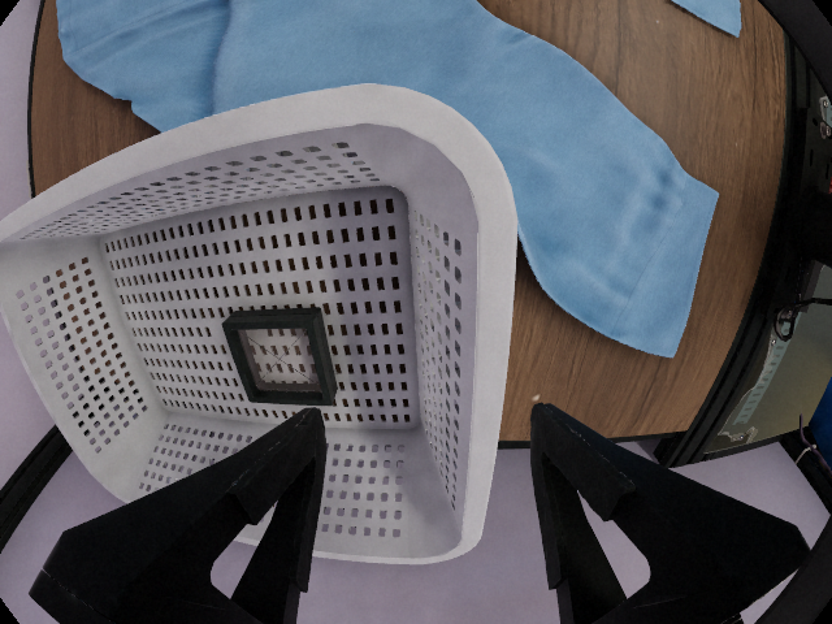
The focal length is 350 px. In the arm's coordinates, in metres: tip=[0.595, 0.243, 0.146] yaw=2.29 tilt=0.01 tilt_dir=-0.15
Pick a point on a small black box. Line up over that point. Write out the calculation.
Small black box: pixel (294, 354)
Where the gripper would land: (429, 298)
Offset right in the picture ≈ -0.095 m
Offset up in the picture ≈ -0.054 m
Picture right, in the arm's axes = (cos(yaw), sin(yaw)) = (cos(2.29), sin(2.29)) = (-0.659, 0.752)
Picture up, in the arm's axes = (-sin(yaw), cos(yaw)) = (-0.752, -0.659)
Move = offset right * picture right + offset up * picture up = -0.095 * (-0.659, 0.752) + (-0.054) * (-0.752, -0.659) = (0.103, -0.036) m
Goal = tip + move = (0.595, 0.243) + (0.103, -0.036) = (0.698, 0.207) m
Distance to move = sqrt(0.103^2 + (-0.036)^2) = 0.109 m
Already lined up (within 0.02 m)? 0.109 >= 0.02, so no
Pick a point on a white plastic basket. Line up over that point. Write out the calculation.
White plastic basket: pixel (446, 367)
Where the gripper would land: (429, 298)
Offset right in the picture ≈ 0.007 m
Offset up in the picture ≈ -0.024 m
Picture right, in the arm's axes = (cos(yaw), sin(yaw)) = (cos(2.29), sin(2.29)) = (-0.659, 0.752)
Picture up, in the arm's axes = (-sin(yaw), cos(yaw)) = (-0.752, -0.659)
Move = offset right * picture right + offset up * picture up = 0.007 * (-0.659, 0.752) + (-0.024) * (-0.752, -0.659) = (0.013, 0.021) m
Goal = tip + move = (0.595, 0.243) + (0.013, 0.021) = (0.608, 0.264) m
Distance to move = sqrt(0.013^2 + 0.021^2) = 0.025 m
Already lined up (within 0.02 m)? 0.025 >= 0.02, so no
